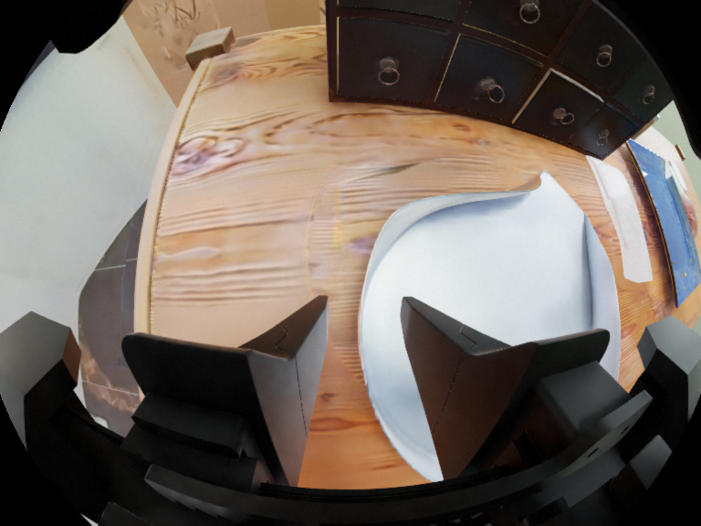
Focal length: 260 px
For this image, determine the depth of the whitish rectangular sheet at (619, 184). Tell me briefly.
Around 219 millimeters.
For this image, determine the depth of the spot at (427, 271). Tell me briefly.
Around 185 millimeters.
For this image, determine the depth of the spot at (515, 262). Tell me briefly.
Around 189 millimeters.
For this image, determine the depth of the spot at (472, 286). Tell me briefly.
Around 183 millimeters.
For this image, determine the depth of the spot at (561, 76). Tell me briefly.
Around 138 millimeters.
For this image, determine the depth of the spot at (528, 122). Tell me briefly.
Around 209 millimeters.
camera to the spot at (266, 494) longer than camera to the spot at (481, 194)? Write 1 for yes and 0 for no.
0
